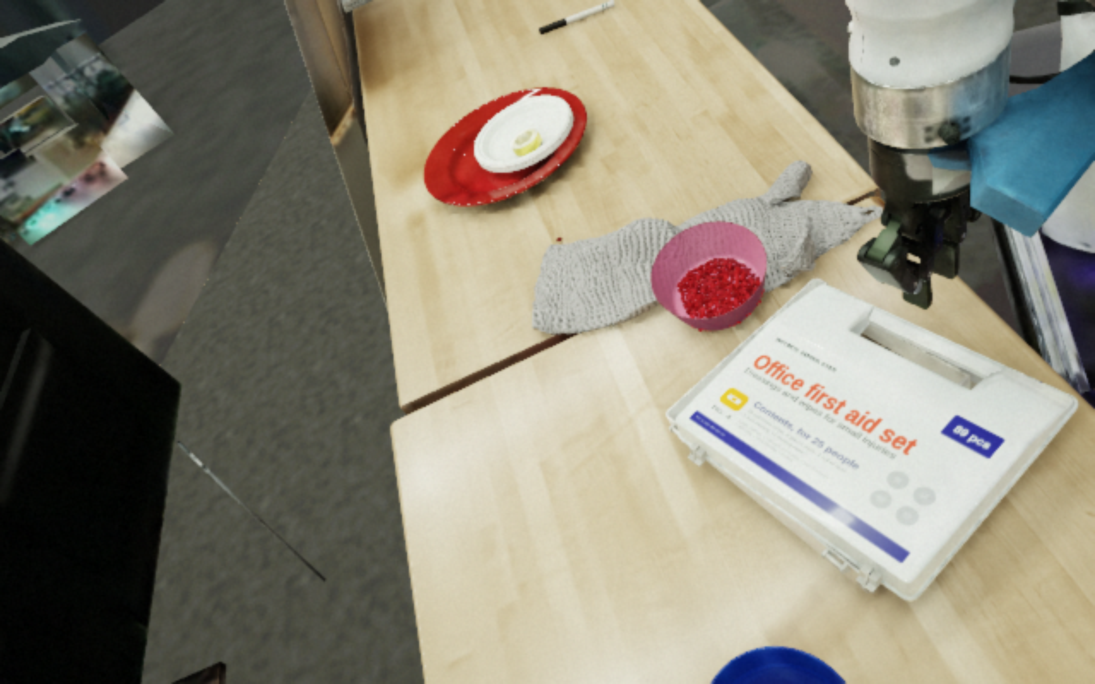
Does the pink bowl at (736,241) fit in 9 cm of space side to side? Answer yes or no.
no
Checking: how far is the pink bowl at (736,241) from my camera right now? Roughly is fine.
83 cm
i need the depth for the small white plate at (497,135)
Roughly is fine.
118 cm
